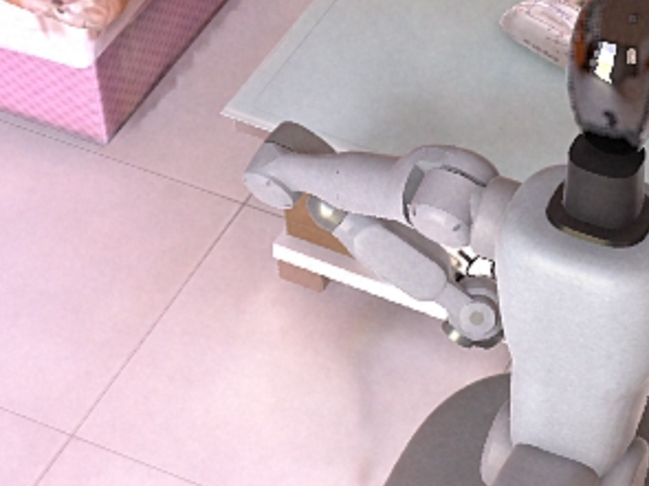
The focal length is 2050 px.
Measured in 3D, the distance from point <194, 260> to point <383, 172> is 0.97 m.
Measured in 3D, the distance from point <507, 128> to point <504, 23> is 0.23 m.
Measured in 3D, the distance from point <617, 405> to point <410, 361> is 0.83 m.
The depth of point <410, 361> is 3.55 m.
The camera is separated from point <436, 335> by 3.59 m.
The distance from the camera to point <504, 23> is 3.44 m.
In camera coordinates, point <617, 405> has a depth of 2.76 m.
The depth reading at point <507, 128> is 3.31 m.
